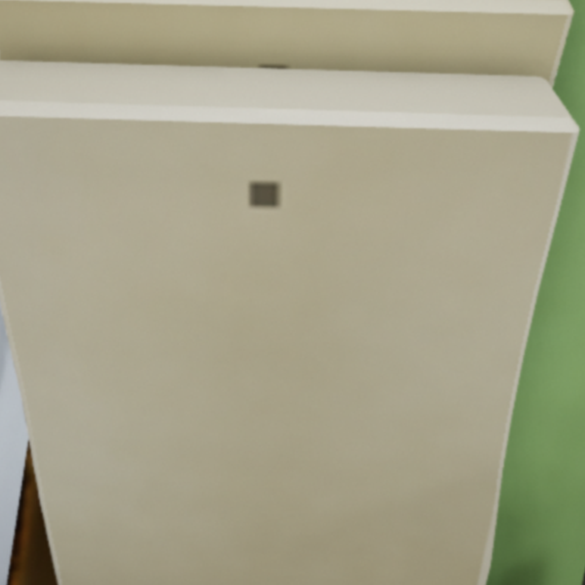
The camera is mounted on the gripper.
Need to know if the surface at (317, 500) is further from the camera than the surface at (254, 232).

Yes

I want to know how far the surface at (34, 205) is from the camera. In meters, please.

0.093 metres

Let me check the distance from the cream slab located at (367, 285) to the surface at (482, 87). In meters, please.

0.020 metres

